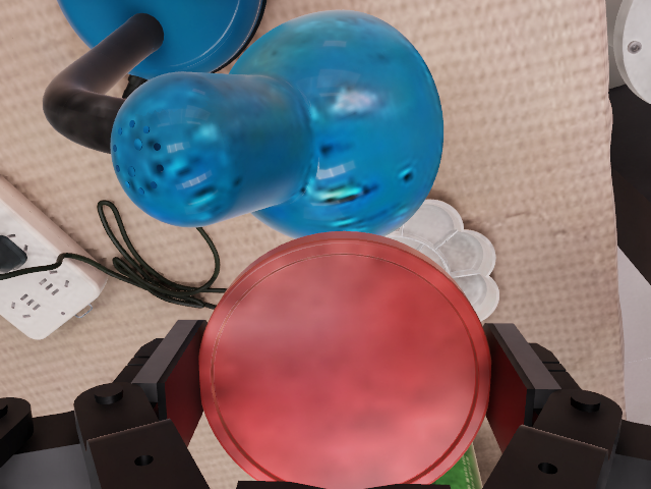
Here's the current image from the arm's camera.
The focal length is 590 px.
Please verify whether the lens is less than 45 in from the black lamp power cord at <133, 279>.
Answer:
Yes
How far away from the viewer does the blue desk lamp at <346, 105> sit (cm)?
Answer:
Roughly 23 cm
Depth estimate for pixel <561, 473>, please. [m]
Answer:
Roughly 0.08 m
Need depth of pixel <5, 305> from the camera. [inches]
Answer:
Roughly 20 in
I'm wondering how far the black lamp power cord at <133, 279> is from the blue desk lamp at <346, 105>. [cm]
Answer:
Roughly 33 cm
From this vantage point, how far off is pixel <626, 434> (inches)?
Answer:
Roughly 4 in
